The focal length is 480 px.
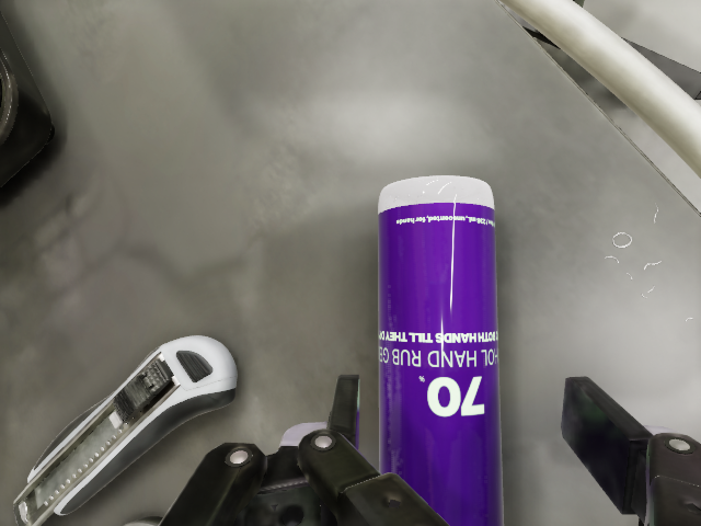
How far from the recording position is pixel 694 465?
4.01 inches

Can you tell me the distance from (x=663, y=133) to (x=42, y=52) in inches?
15.48

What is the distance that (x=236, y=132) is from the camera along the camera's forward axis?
0.262 m

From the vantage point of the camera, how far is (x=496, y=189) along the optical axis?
0.218m

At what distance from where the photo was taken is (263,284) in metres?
0.249

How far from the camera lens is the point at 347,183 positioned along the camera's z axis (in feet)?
0.787

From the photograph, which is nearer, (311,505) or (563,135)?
(311,505)

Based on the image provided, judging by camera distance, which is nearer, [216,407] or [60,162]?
[216,407]

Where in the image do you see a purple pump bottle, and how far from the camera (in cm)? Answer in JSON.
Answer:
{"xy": [428, 315], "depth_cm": 17.3}

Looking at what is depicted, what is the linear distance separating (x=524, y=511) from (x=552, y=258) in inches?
4.27

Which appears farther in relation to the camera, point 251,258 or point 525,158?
point 251,258

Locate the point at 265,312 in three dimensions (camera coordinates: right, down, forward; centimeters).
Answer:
(-4.4, 2.6, 24.7)

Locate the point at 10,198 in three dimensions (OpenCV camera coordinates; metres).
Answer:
(-0.220, -0.042, 0.310)

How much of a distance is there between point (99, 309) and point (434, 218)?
0.211 meters

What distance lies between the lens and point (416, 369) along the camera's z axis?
0.173 meters

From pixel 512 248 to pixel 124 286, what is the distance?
21.3 centimetres

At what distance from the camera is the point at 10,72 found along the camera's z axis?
0.835ft

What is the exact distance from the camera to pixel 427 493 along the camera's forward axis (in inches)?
6.62
